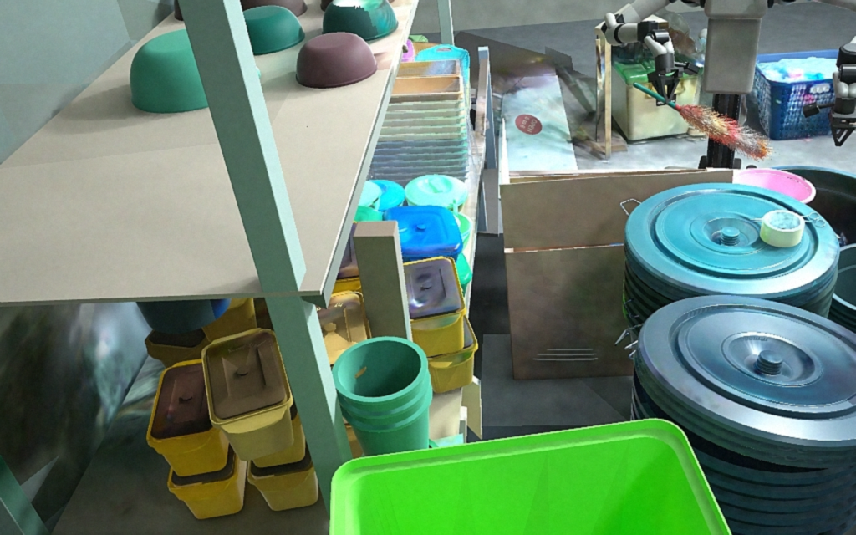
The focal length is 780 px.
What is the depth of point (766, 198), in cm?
209.1
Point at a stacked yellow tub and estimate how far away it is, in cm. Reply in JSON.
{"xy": [224, 499], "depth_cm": 151.1}
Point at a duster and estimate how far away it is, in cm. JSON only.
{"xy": [755, 148], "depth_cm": 242.6}
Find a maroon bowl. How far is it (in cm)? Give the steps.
Pixel: (343, 64)
Opposite edges: (296, 60), (375, 60)
Apparent size = 375 - 296 = 79 px
Real size ≈ 16.4 cm
Depth = focal length * real size / apparent size = 780 * 16.4 / 79 = 161.9 cm
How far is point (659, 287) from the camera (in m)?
1.90
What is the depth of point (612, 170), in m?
2.76
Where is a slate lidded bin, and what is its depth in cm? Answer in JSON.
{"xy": [712, 331], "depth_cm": 163.3}
